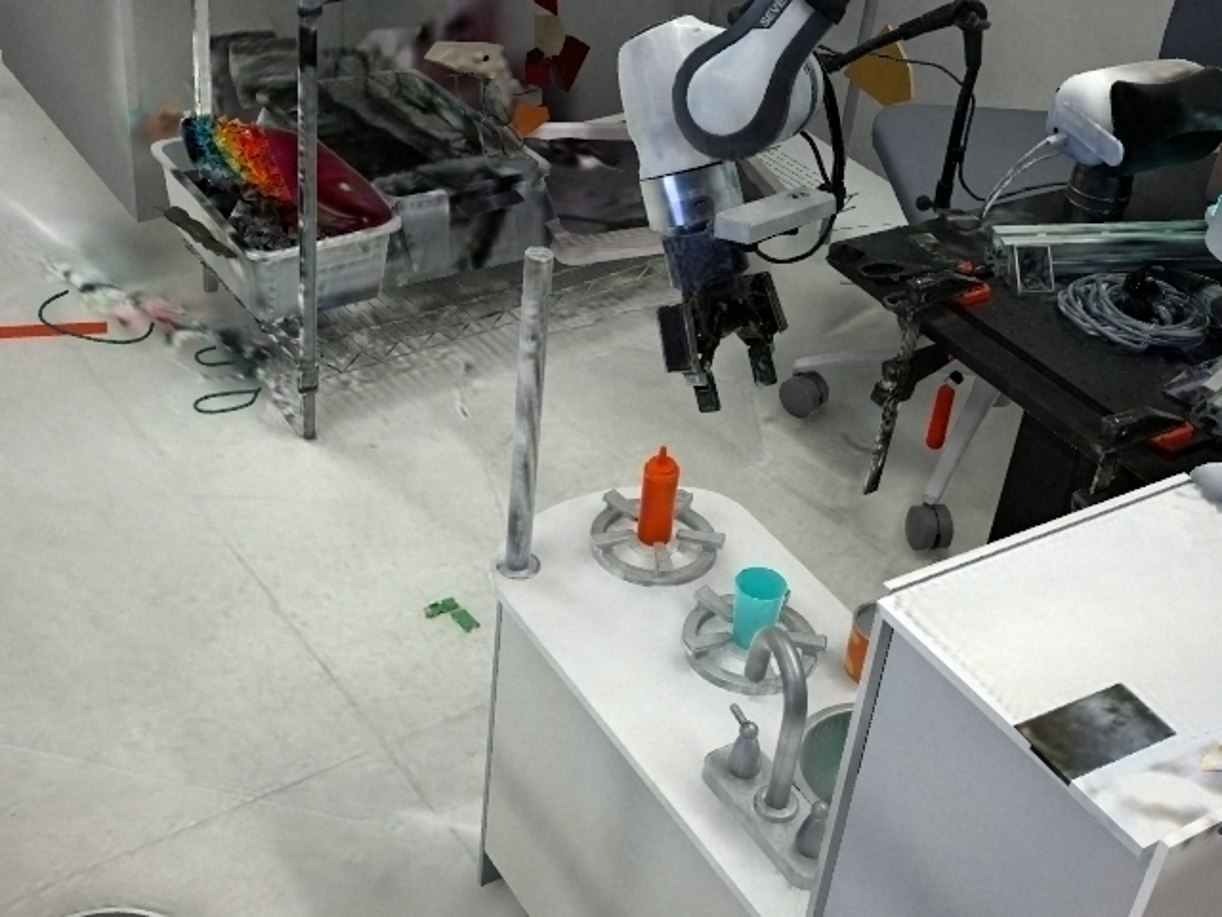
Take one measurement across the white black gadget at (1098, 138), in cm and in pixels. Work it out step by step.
Actual span ≈ 10.9 cm
Edges: (1082, 74), (1109, 177)
Apparent span = √((1109 − 1082)² + (177 − 74)²) = 106 px
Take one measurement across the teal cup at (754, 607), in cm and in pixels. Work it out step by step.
Actual span ≈ 4.4 cm
Edges: (733, 606), (780, 610)
Apparent span = √((780 − 733)² + (610 − 606)²) = 47 px
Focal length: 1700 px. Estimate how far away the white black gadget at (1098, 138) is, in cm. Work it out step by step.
Depth = focal length × actual span ÷ apparent span = 1700 × 10.9 ÷ 106 = 174.8 cm
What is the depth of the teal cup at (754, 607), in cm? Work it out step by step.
Depth = focal length × actual span ÷ apparent span = 1700 × 4.4 ÷ 47 = 159.1 cm
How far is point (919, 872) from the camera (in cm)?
118.3
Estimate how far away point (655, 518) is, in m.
1.695
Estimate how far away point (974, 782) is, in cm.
110.4
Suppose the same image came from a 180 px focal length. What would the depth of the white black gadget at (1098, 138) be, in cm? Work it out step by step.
Depth = focal length × actual span ÷ apparent span = 180 × 10.9 ÷ 106 = 18.5 cm
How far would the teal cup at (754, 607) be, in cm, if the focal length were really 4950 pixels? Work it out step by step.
Depth = focal length × actual span ÷ apparent span = 4950 × 4.4 ÷ 47 = 463.4 cm
